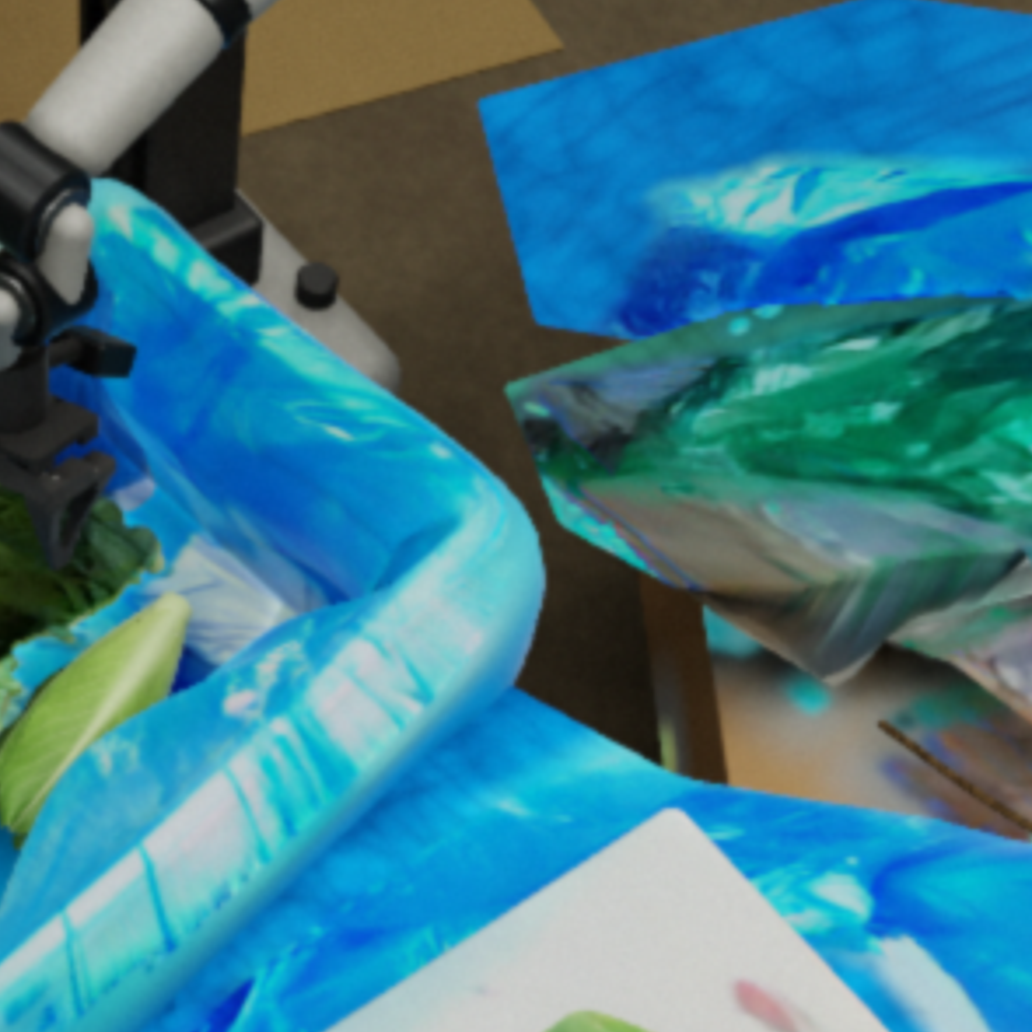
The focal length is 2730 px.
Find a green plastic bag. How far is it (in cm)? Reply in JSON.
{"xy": [928, 470], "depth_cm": 220.7}
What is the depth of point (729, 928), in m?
1.713
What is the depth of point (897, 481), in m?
2.196
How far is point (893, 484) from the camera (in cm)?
219.5
